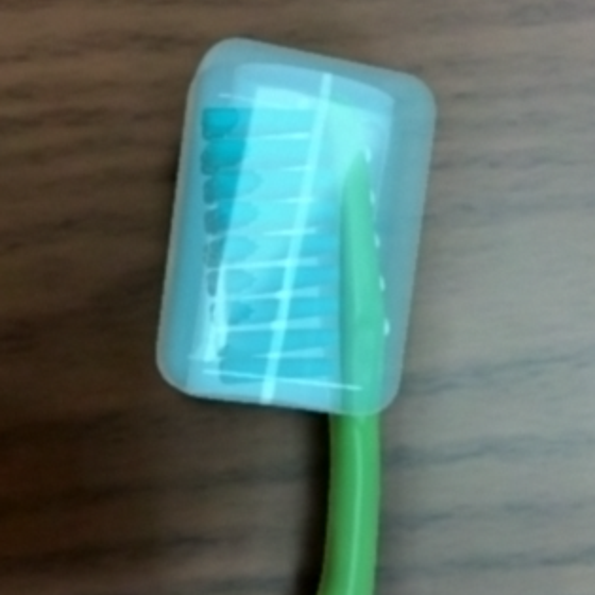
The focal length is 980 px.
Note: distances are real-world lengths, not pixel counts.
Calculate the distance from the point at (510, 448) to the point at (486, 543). 12 mm.
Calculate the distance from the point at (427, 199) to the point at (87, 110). 41 mm.
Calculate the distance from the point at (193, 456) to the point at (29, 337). 24 mm.
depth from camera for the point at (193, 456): 117 mm.
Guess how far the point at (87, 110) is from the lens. 119 mm.
